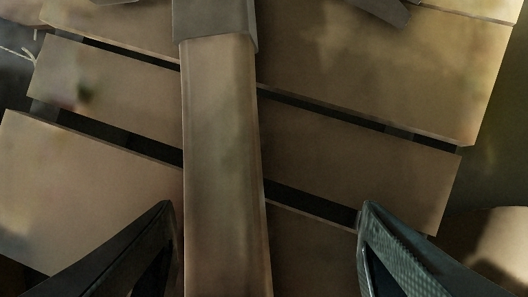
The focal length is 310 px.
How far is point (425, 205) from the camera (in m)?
0.134
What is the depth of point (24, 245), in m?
0.155
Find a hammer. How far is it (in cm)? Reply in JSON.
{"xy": [218, 216], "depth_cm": 11.1}
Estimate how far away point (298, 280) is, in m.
0.133
